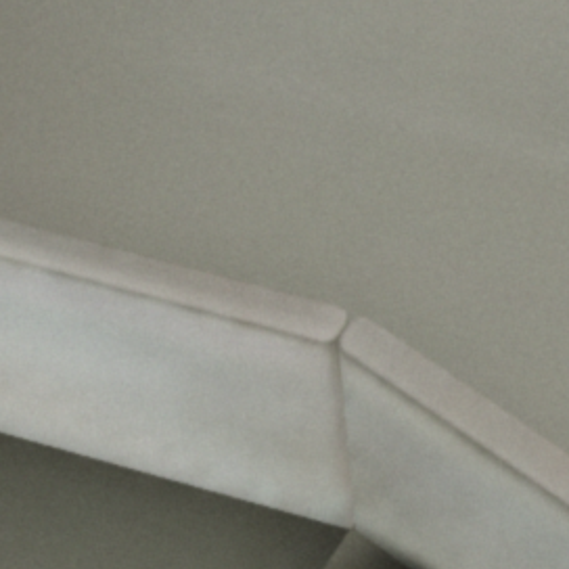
- Quick one: depth of the surface at x=388, y=352? Measure in millimeters.
- Close to 104 millimeters.
- Work out how far the surface at x=235, y=494 is from the camera's viewpoint. Measure in millimeters.
- I'd say 163 millimeters.
- Looking at this photo, what's the depth of the surface at x=381, y=404? Measure in millimeters.
- 109 millimeters from the camera.
- How far does the surface at x=335, y=398 lie from the point of view of this shot? Measure in millimeters.
- 117 millimeters or so.
- Measure how far the surface at x=381, y=404 and the surface at x=388, y=352 are from each other. Measure in millimeters.
- About 7 millimeters apart.
- If I drew a straight line from the surface at x=126, y=360 to the surface at x=335, y=398, how long would it be? Measure in millimeters.
- About 18 millimeters.
- Looking at this photo, what's the depth of the surface at x=126, y=360? Measure in millimeters.
- Approximately 124 millimeters.
- Length of the straight line joining the surface at x=166, y=285 and the surface at x=235, y=494? Measure in millimeters.
- That's roughly 60 millimeters.
